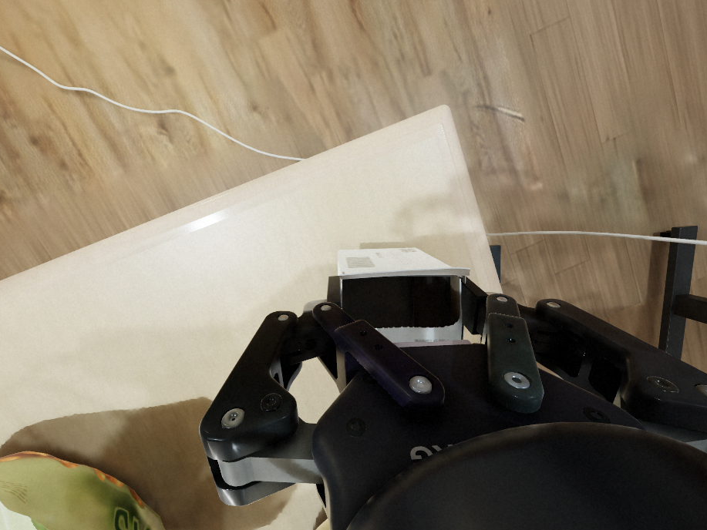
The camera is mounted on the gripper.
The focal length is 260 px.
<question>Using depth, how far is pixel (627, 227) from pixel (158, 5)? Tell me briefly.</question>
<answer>Between pixel (627, 227) and pixel (158, 5), the distance is 191.4 centimeters.</answer>
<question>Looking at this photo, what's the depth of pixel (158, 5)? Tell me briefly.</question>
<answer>The range from the camera to pixel (158, 5) is 80.9 centimeters.</answer>
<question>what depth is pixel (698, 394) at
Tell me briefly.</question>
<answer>By my estimate, pixel (698, 394) is 7.4 centimeters from the camera.</answer>
